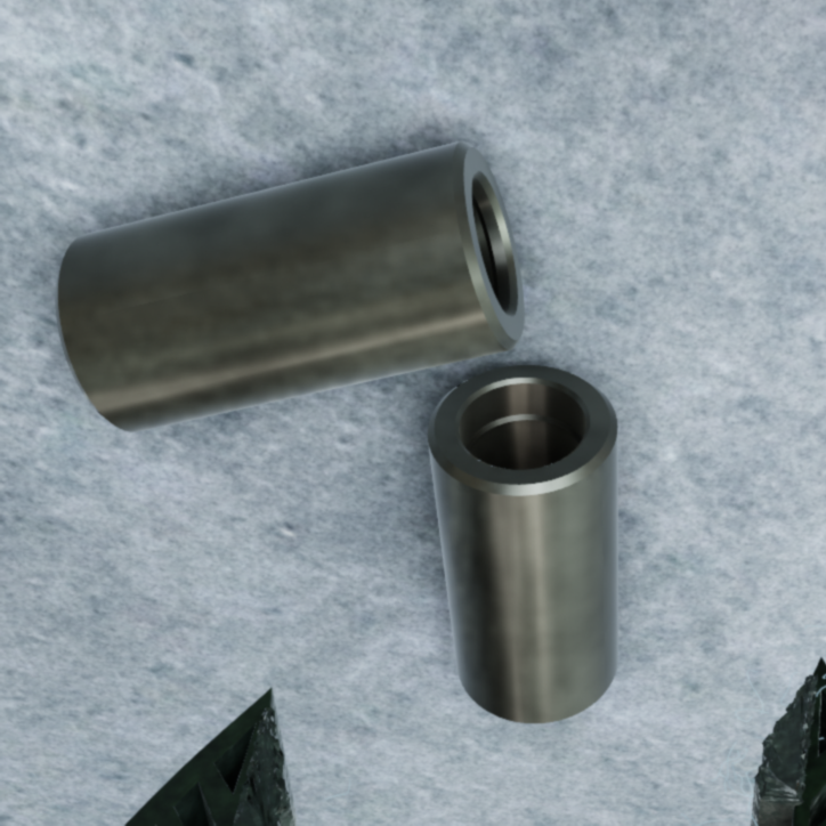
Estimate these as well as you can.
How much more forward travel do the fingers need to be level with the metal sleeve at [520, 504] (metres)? Still 0.023 metres.
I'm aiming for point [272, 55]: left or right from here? Left, judging by the image.
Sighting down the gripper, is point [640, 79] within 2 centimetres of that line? No
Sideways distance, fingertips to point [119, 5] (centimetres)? I'd say 4.0 centimetres left.
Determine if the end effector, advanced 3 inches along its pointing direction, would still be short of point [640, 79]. No
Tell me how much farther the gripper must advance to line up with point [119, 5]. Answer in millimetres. Close to 37 millimetres.
